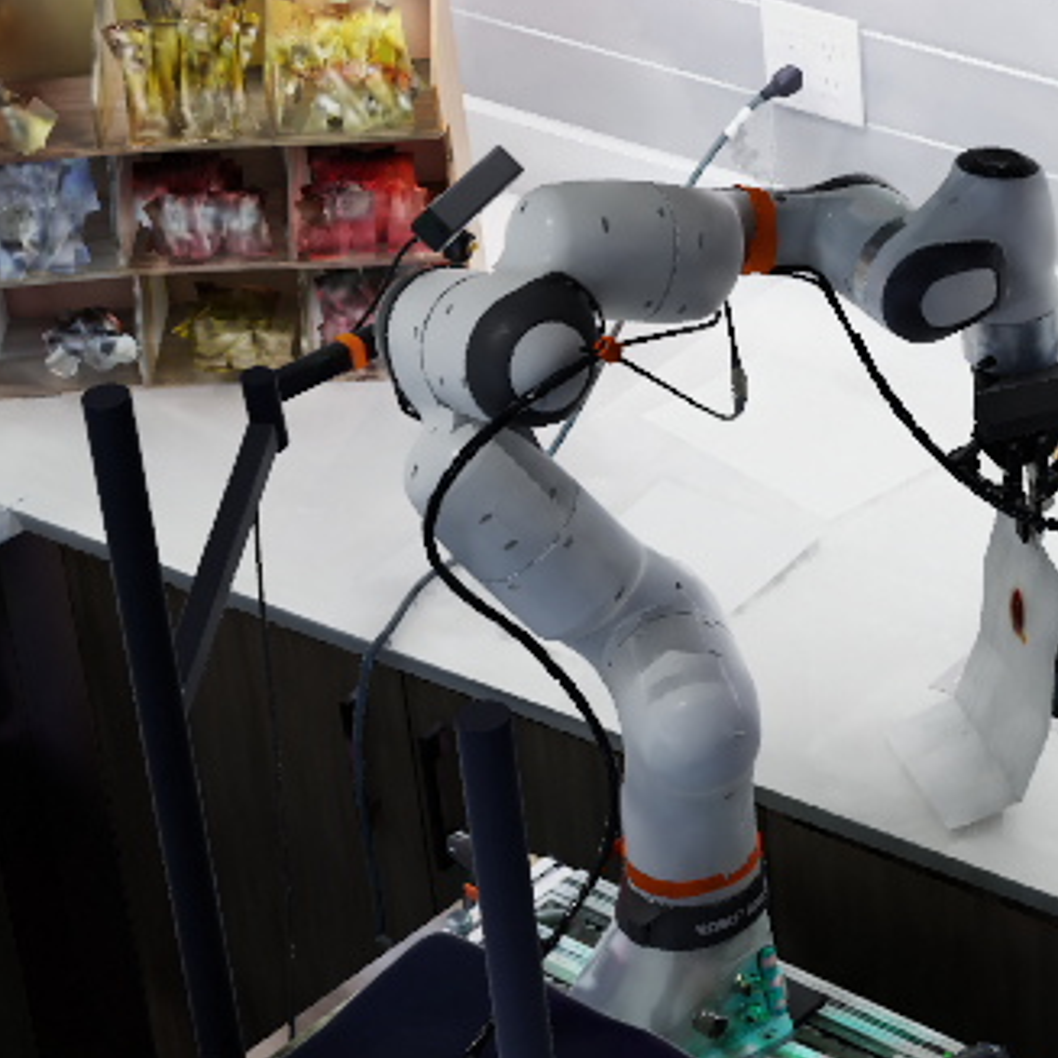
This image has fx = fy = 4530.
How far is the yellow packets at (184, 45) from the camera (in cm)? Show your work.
Actual span ≈ 13.8 cm
Opposite edges: (113, 53), (255, 38)
Apparent span = sqrt((255 - 113)^2 + (53 - 38)^2) = 143 px
Distance from the camera = focal length * actual span / apparent span = 4530 * 13.8 / 143 = 437.2 cm
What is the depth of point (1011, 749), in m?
3.922
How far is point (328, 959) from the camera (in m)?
4.510
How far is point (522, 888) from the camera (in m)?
3.041
